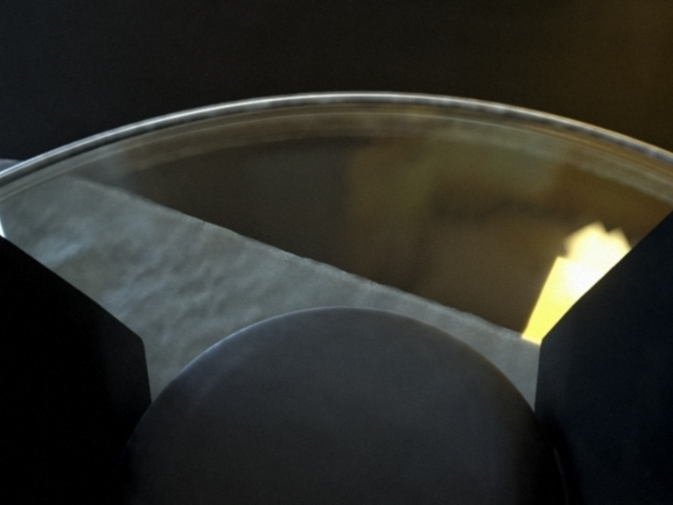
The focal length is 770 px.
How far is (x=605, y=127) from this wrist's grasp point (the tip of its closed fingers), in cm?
14.8

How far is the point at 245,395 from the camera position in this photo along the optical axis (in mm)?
87

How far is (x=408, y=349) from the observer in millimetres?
91

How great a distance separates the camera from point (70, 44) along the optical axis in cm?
25.3

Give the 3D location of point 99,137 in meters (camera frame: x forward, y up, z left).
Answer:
(0.197, 0.029, 0.060)

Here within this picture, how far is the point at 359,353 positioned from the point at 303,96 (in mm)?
128

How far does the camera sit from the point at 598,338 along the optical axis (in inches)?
2.91

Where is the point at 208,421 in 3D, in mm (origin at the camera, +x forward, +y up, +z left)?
(85, -19, 14)

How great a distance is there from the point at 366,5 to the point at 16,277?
21.8 centimetres

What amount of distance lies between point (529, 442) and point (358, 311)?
0.026 m

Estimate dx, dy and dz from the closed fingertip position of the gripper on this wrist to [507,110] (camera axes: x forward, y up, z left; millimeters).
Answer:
(99, 53, -45)

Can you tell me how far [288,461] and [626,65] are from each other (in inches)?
7.85

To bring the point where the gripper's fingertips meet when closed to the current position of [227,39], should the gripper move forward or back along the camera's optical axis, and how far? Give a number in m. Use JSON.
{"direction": "forward", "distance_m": 0.151}

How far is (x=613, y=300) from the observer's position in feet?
0.228

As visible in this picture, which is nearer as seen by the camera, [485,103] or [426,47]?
[485,103]

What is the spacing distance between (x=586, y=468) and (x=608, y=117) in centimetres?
16.3

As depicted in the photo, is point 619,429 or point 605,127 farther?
point 605,127

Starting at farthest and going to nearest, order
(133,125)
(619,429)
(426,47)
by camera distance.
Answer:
1. (426,47)
2. (133,125)
3. (619,429)

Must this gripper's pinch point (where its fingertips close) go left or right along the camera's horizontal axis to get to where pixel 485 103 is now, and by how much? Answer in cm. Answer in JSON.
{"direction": "right", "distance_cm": 4.0}

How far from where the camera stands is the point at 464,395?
3.39 inches

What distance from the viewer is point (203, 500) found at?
0.079 metres

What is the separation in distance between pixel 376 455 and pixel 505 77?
177 mm

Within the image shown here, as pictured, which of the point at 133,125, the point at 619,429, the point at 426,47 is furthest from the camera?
the point at 426,47

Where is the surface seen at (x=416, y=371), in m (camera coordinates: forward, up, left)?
(0.088, -0.014, -0.009)

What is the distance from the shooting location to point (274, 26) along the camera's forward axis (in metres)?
0.256

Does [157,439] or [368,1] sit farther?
[368,1]

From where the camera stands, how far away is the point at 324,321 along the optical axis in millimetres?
94
